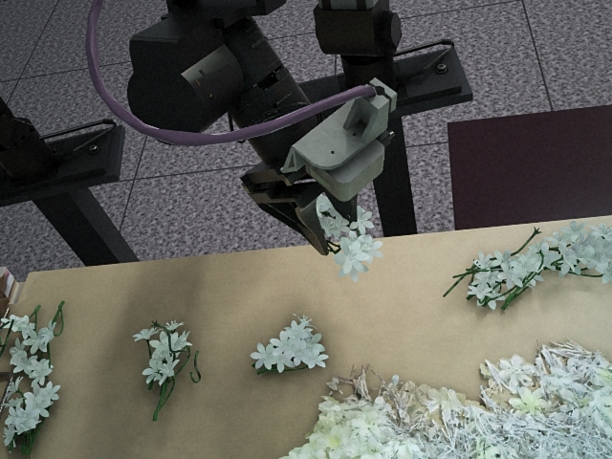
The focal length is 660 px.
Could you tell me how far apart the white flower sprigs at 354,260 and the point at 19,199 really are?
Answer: Around 530 millimeters.
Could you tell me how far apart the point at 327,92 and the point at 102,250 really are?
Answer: Around 421 millimeters.
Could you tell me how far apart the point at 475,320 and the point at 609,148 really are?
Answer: Around 612 millimeters.
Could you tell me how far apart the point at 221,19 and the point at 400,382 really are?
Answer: Around 351 millimeters.
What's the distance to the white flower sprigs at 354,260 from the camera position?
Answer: 547 millimeters or so.
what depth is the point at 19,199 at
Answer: The point at 19,199 sits about 868 millimeters away.
